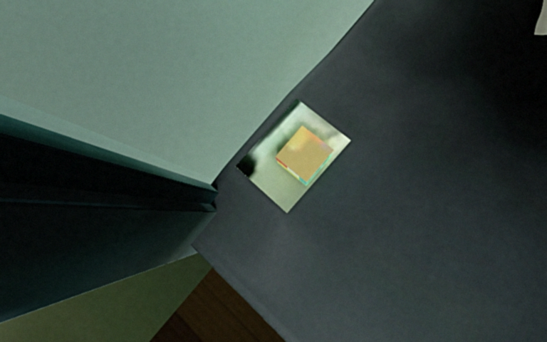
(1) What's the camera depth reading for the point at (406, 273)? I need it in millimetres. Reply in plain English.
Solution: I'd say 413 millimetres.
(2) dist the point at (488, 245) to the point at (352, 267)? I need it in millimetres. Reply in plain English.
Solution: It comes to 220 millimetres.
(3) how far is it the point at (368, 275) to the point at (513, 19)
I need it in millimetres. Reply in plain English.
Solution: Roughly 544 millimetres.
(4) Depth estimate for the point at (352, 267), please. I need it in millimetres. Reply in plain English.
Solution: The depth is 424 millimetres.
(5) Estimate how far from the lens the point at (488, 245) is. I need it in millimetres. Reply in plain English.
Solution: Around 406 millimetres.
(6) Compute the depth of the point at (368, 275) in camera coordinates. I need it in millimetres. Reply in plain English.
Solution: Its depth is about 419 millimetres.
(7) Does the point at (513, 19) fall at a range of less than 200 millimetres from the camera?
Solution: No
